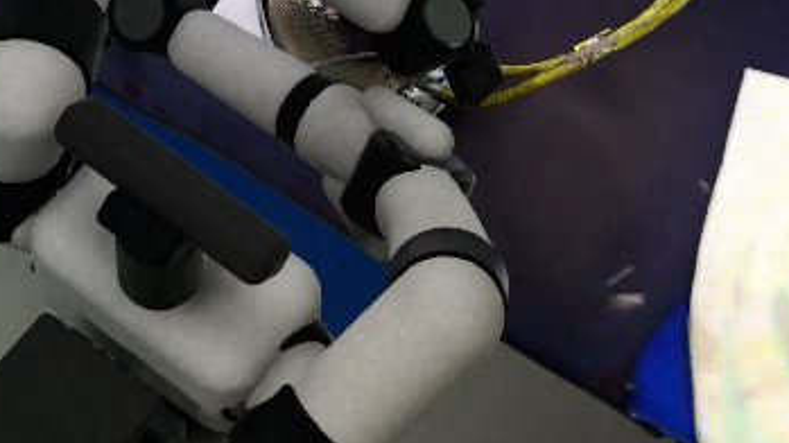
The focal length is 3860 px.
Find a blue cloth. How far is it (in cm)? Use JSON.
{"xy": [656, 396], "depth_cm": 323.4}
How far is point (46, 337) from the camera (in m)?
2.70
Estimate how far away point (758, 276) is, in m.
3.25
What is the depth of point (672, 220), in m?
3.31
